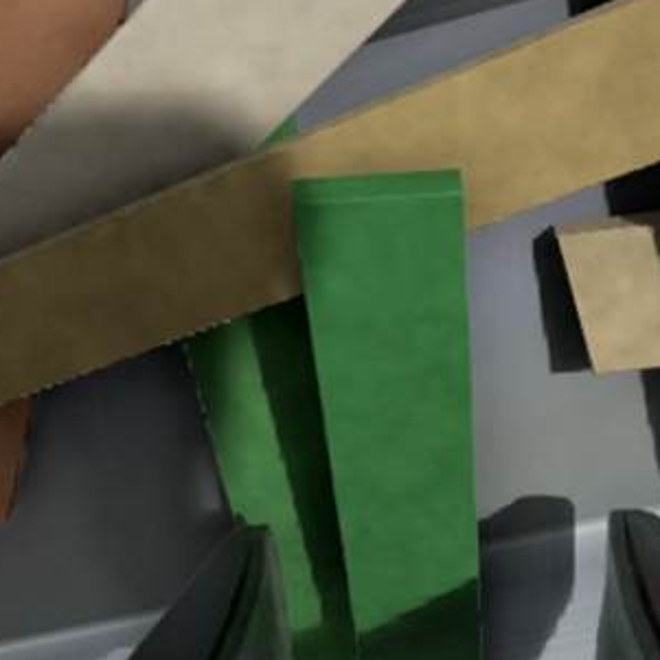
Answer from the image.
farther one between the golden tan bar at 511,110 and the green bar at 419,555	The green bar
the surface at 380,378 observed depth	8 centimeters
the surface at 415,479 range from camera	9 centimeters
